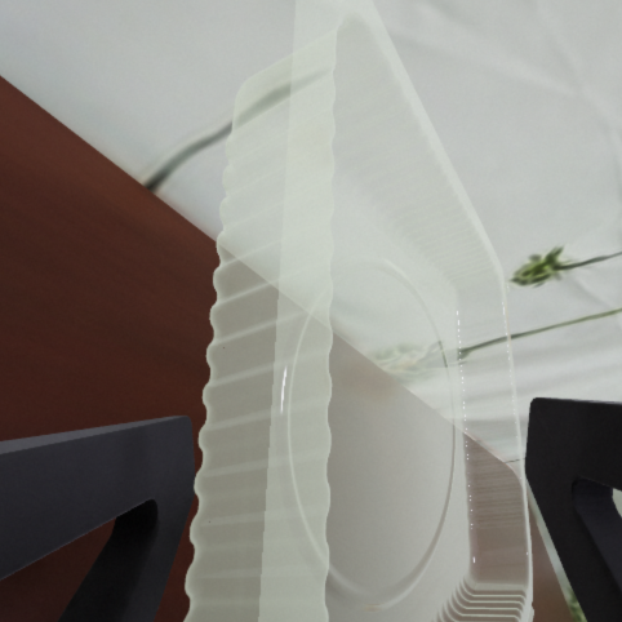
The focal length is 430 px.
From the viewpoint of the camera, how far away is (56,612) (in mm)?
102

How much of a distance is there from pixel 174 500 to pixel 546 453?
0.057 meters

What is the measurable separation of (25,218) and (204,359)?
7.5 cm

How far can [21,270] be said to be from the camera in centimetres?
12.9

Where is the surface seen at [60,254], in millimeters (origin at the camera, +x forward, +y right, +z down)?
(142, -78, -18)

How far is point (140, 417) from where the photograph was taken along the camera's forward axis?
140mm

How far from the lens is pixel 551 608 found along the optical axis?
1.523 feet

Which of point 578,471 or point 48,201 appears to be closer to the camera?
point 578,471

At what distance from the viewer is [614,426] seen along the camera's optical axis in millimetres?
48

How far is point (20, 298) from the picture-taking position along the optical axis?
125 millimetres

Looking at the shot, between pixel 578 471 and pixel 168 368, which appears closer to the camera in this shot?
pixel 578 471

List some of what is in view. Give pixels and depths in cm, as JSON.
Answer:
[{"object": "clear plastic box", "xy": [426, 565], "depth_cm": 15.3}]

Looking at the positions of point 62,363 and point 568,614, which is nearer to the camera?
point 62,363

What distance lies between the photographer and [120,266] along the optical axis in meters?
0.161

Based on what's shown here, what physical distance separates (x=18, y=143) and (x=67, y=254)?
0.132 feet

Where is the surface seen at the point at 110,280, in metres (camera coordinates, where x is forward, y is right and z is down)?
(0.154, -0.068, -0.011)

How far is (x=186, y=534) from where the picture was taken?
5.36 inches
